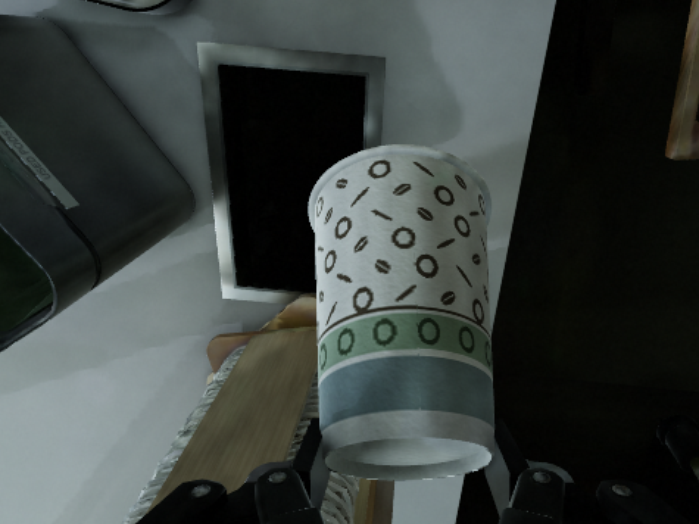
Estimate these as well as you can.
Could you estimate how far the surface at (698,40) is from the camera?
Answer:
~48.8 cm
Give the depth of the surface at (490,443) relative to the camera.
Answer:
~14.4 cm
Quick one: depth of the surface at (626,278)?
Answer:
~139.2 cm
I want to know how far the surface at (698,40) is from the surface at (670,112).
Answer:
~85.5 cm
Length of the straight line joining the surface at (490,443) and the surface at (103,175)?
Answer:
~41.8 cm
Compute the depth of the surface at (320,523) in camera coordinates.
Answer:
~10.0 cm
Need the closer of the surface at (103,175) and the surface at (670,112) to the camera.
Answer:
the surface at (103,175)
